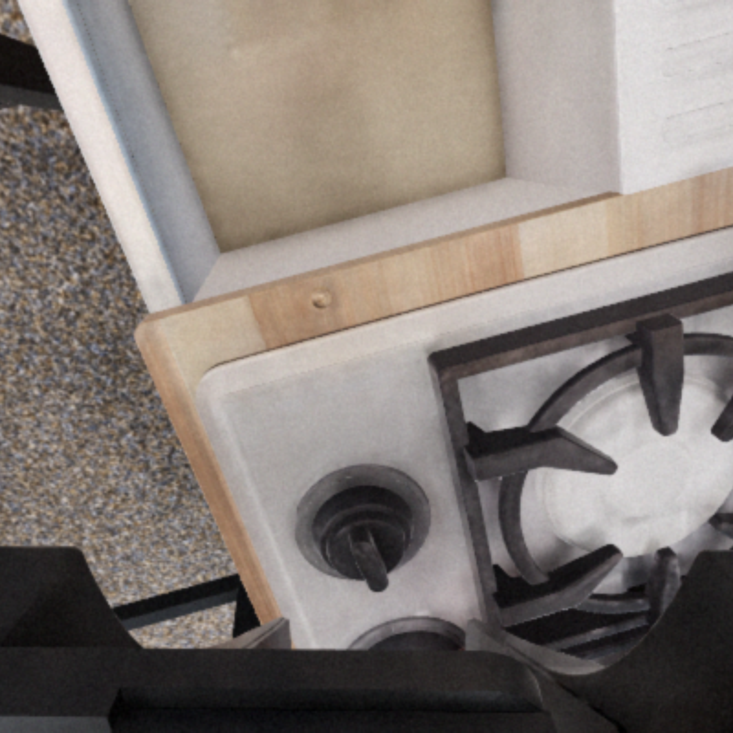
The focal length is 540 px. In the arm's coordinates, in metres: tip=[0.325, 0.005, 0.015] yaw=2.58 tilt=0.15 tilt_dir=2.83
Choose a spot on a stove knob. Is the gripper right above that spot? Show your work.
Stove knob: at (372, 543)
Spot straight below the gripper: (366, 566)
Error right in the picture ≈ 0.002 m
Error up in the picture ≈ 0.006 m
Picture right, in the arm's axes = (cos(yaw), sin(yaw)) = (cos(2.58), sin(2.58)) = (-0.846, 0.533)
Picture up, in the arm's axes = (-sin(yaw), cos(yaw)) = (-0.533, -0.846)
Move = error right * picture right + error up * picture up = 0.002 * (-0.846, 0.533) + 0.006 * (-0.533, -0.846) = (-0.005, -0.004) m
Target = tip + move = (0.325, 0.005) + (-0.005, -0.004) = (0.320, 0.001) m
Length of the move = sqrt((-0.005)^2 + (-0.004)^2) = 0.006 m
Lined up (within 0.02 m)? 0.006 < 0.02, so yes
